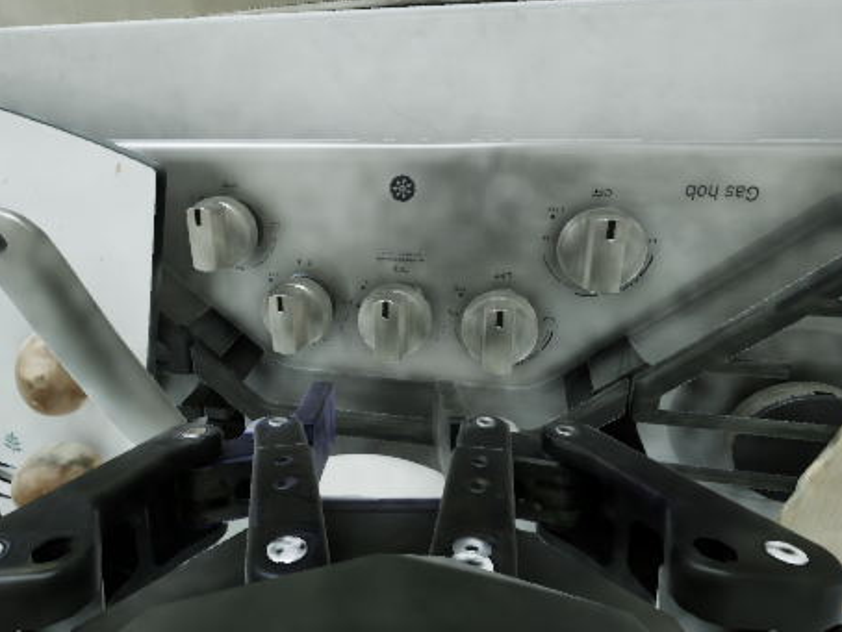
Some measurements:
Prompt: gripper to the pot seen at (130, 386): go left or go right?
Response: I'm going with left.

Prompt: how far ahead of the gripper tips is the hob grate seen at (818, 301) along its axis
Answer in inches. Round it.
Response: 3 inches along the approach axis.

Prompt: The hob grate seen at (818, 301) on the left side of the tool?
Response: no

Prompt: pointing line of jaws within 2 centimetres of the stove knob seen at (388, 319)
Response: yes

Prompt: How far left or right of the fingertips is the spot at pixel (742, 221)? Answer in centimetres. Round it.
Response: 19 centimetres to the right, more or less.

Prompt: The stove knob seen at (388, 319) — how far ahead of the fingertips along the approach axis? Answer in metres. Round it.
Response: About 0.11 metres along the axis.

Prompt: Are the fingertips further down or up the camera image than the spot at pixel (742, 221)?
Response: The fingertips are further down in the camera image.

